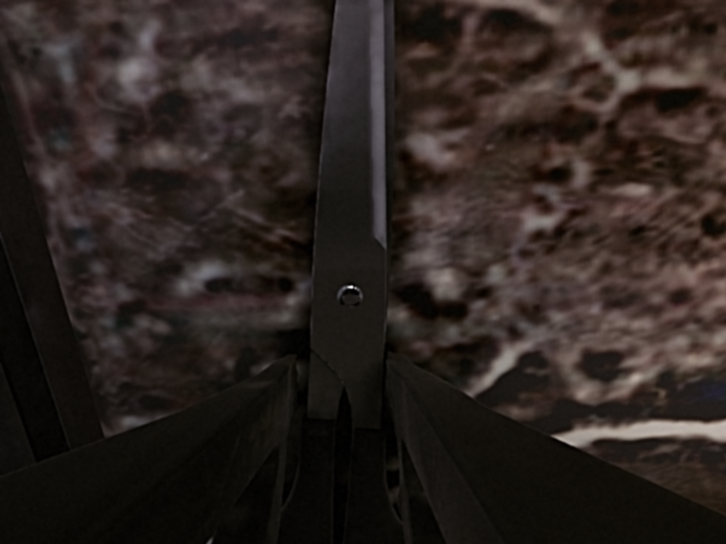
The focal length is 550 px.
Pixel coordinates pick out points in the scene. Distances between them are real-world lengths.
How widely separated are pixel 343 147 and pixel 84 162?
42 millimetres

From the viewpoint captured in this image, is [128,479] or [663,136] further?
[663,136]

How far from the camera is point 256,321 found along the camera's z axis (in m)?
0.095

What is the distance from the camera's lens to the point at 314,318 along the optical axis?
0.088 m

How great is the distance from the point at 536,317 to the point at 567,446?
46 millimetres

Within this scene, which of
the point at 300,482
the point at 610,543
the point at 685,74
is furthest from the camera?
the point at 300,482

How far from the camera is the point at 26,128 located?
8.6cm

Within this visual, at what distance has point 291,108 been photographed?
0.270 feet

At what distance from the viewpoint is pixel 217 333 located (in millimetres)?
96

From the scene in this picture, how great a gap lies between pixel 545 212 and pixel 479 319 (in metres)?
0.021

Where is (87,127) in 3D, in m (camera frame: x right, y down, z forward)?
(-0.043, -0.022, 0.085)

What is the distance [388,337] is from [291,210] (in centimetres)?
2.7

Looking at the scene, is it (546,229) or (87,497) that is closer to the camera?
(87,497)

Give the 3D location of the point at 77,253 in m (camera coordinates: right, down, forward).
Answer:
(-0.048, -0.003, 0.093)

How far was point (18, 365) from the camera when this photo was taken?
0.151 metres

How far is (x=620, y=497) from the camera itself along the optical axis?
0.121 feet

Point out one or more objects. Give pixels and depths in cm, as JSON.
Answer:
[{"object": "black handled scissors", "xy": [365, 78], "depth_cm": 7.5}]

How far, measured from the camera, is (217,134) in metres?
0.084
